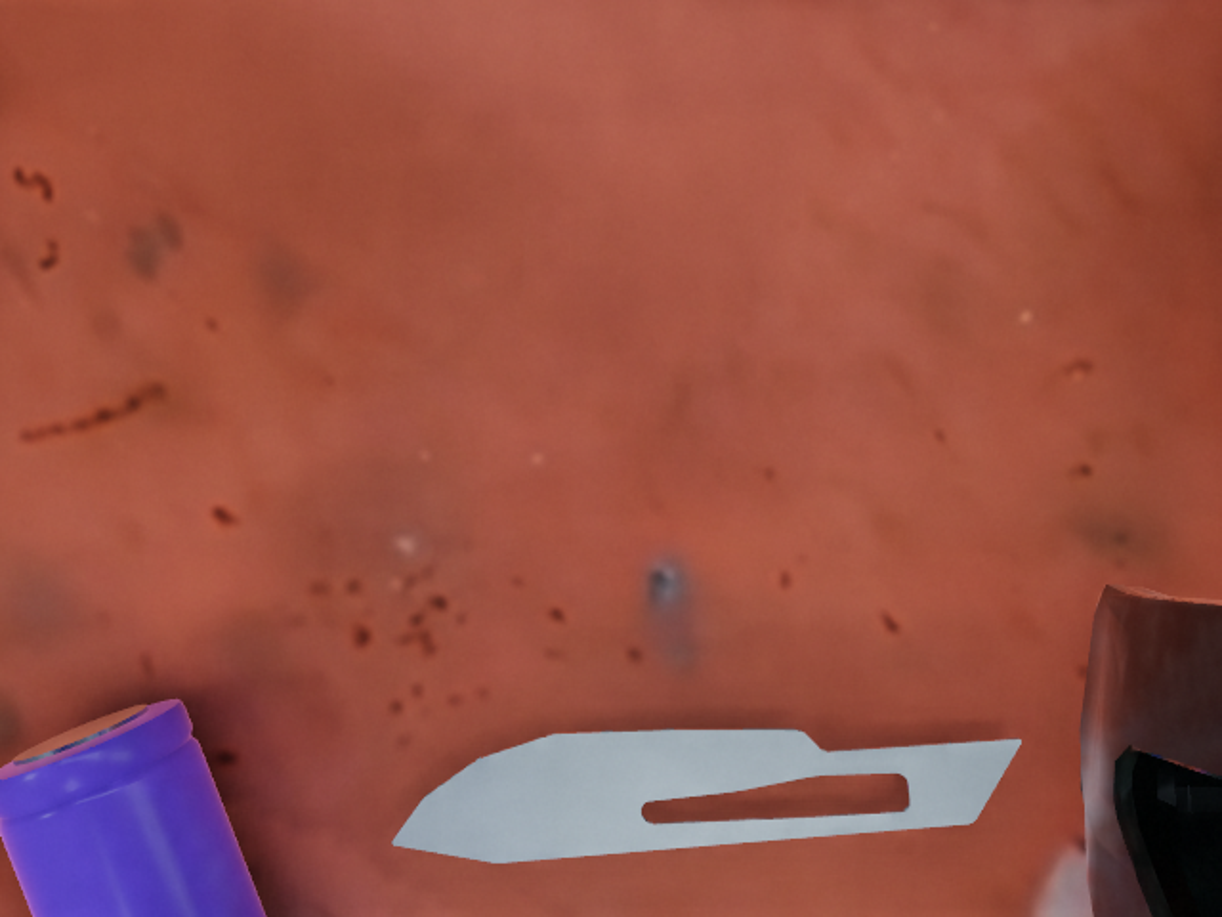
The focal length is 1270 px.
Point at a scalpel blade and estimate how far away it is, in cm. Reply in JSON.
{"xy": [510, 814], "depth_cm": 12.1}
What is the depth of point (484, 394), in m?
0.121
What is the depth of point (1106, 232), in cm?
11.7
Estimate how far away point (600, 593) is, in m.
0.121
